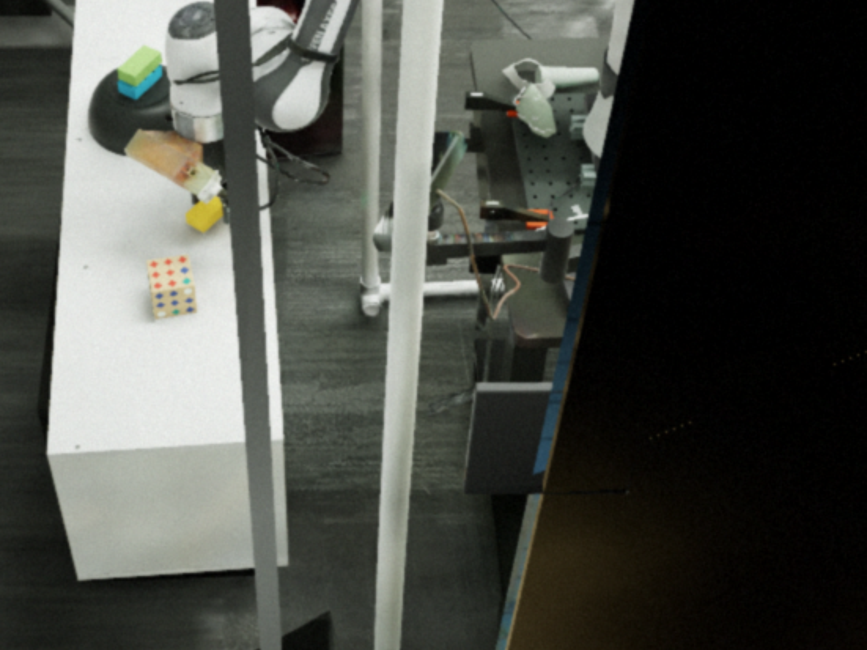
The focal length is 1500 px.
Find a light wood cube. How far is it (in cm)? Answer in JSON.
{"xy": [175, 288], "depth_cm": 197.5}
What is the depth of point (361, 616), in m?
2.65
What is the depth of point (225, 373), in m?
1.96
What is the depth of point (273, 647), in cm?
98.1
